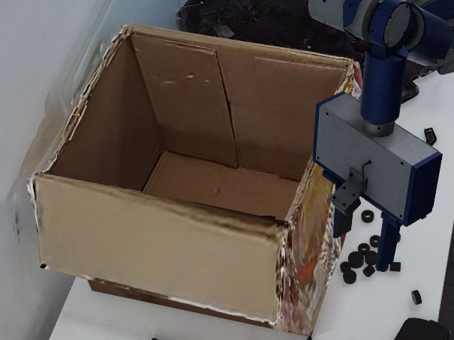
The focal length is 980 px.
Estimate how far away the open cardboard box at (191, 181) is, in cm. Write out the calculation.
Real span ≈ 42.4 cm
Endpoints: (165, 306), (222, 38)
Span in the image = √((222 - 165)² + (306 - 38)²) = 274 px
Depth = focal length × real span / span in the image = 980 × 42.4 / 274 = 151.6 cm
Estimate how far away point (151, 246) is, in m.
1.37
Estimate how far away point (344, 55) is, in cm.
174.0
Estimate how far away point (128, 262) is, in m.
1.39
